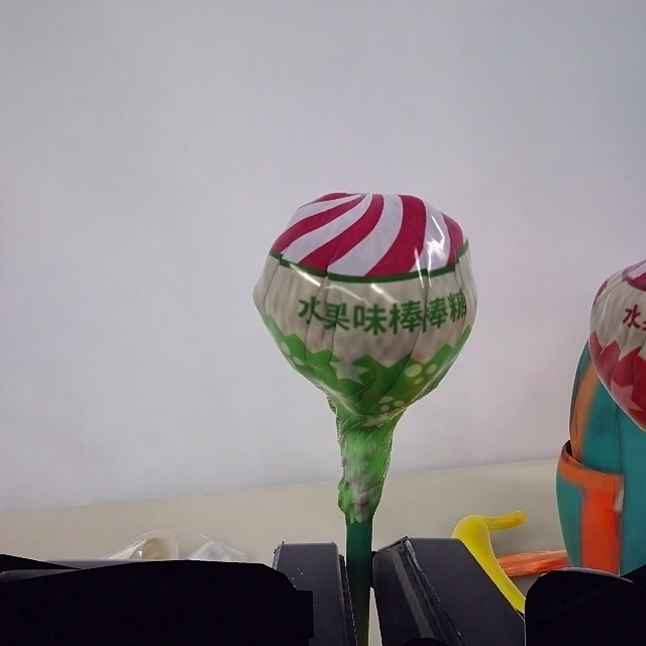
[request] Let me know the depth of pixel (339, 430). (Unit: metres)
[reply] It's 0.069 metres away.
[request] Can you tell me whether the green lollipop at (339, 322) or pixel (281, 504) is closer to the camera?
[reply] That would be the green lollipop at (339, 322).
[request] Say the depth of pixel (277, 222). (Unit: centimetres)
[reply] I'd say 57.6 centimetres.
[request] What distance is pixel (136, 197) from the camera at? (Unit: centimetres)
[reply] Its depth is about 56.8 centimetres.
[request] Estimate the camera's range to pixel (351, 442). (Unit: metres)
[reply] Approximately 0.067 metres.
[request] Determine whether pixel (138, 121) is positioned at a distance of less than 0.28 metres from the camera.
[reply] no
